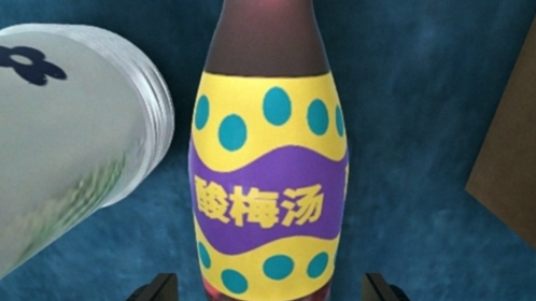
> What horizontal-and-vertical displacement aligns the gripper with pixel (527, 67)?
Right: 11.1 centimetres, up: 9.8 centimetres
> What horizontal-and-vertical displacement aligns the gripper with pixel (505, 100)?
Right: 10.9 centimetres, up: 8.5 centimetres
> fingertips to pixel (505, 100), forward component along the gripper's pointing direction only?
1.7 centimetres
